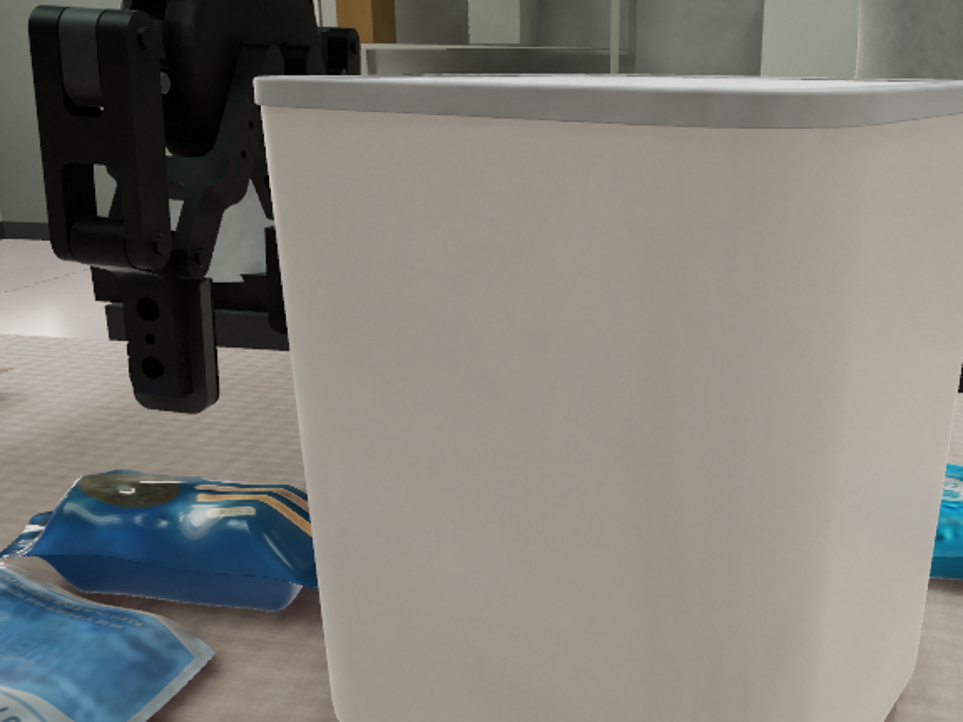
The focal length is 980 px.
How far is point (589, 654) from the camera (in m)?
0.191
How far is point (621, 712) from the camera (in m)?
0.191
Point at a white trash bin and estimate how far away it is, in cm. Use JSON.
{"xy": [606, 527], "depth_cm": 18.1}
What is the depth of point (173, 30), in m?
0.244
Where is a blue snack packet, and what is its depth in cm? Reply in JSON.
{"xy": [134, 542], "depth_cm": 31.0}
